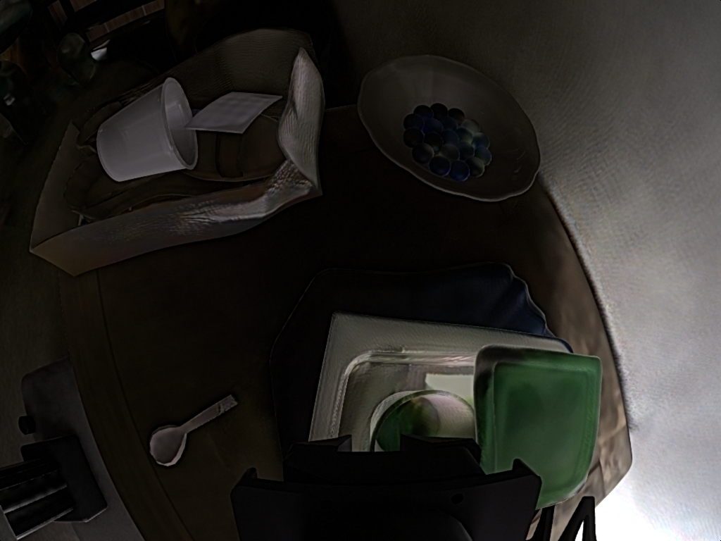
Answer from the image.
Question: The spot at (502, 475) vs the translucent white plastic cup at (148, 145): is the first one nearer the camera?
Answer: Yes

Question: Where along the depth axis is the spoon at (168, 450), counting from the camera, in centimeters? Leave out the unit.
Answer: 20.8

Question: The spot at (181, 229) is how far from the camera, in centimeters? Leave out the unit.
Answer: 24.0

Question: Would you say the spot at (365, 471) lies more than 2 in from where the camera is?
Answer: Yes

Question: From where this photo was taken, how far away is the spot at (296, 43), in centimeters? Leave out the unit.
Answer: 27.0

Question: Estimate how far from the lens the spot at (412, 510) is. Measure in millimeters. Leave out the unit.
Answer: 71

